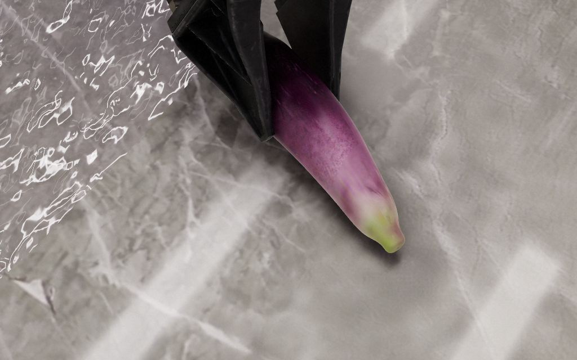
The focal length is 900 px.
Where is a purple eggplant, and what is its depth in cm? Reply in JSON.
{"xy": [296, 129], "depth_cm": 50.3}
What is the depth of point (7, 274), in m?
0.51
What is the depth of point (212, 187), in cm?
53.2
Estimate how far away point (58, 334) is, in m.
0.48
